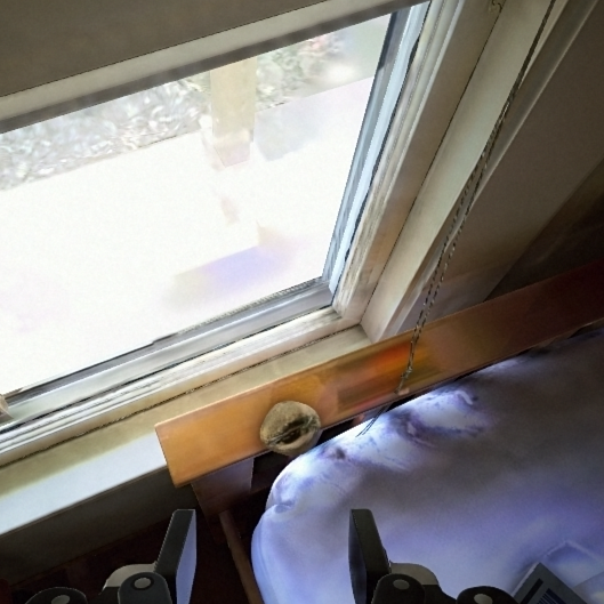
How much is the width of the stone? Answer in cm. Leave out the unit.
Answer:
5.1
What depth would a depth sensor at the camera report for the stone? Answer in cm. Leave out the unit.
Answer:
55.6
